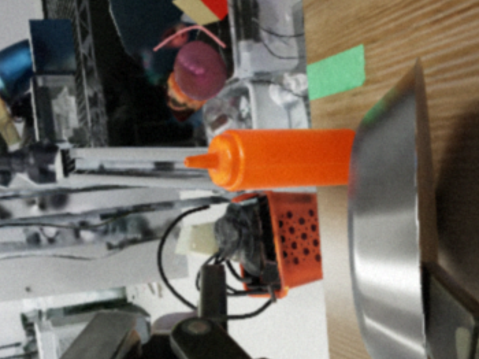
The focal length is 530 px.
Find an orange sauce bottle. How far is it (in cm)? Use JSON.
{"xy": [253, 158], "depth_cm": 28.1}
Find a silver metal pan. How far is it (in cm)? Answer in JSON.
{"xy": [389, 256], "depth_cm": 15.7}
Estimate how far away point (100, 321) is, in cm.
11.5
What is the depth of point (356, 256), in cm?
17.0
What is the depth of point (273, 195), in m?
1.482
